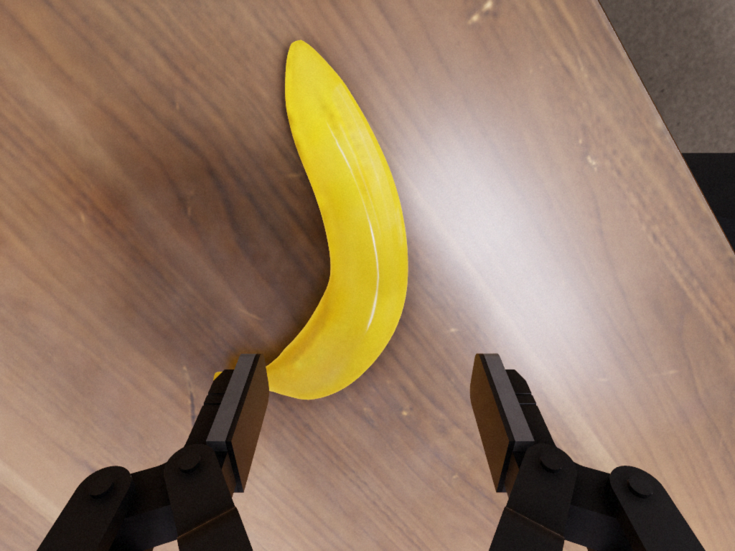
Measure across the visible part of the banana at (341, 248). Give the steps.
Physical size ~ 13.2 cm
Opposite edges: (332, 393), (351, 95)
Apparent size = sqrt((351 - 332)**2 + (393 - 95)**2) = 299 px
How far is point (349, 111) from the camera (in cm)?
17.0
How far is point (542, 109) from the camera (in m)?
0.195
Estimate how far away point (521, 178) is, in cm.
20.4
